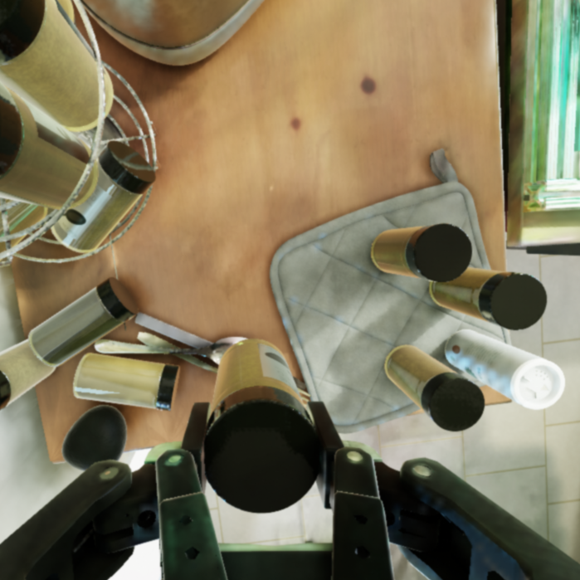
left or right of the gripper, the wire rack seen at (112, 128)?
Left.

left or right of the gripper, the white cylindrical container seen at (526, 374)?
Right.

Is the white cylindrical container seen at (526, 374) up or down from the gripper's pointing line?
Down.

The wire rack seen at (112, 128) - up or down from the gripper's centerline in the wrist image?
Up.

